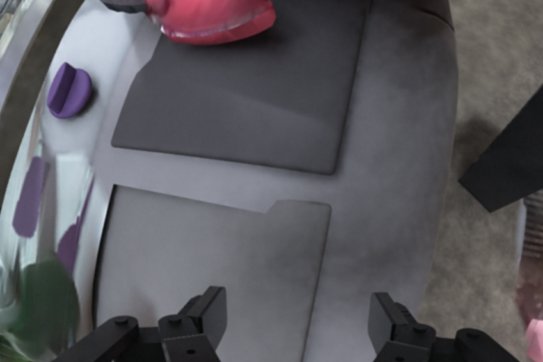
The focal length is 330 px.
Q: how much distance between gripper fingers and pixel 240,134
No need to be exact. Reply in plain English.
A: Straight-line range from the fingertips to pixel 240,134: 13 centimeters.
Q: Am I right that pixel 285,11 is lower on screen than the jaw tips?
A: No.
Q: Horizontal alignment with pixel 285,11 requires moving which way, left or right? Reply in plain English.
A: Horizontally, pixel 285,11 is offset from the gripper to the left.
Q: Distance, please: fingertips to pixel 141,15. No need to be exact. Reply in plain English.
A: The separation between the fingertips and pixel 141,15 measures 31 centimeters.
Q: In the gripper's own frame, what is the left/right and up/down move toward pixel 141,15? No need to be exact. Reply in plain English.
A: To center pixel 141,15 on the tool axis, the gripper moves 16 centimeters left and 22 centimeters up.
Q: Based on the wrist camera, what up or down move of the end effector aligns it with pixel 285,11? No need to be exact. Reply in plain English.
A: To line the gripper up with pixel 285,11 in its own frame, it must move 19 centimeters up.
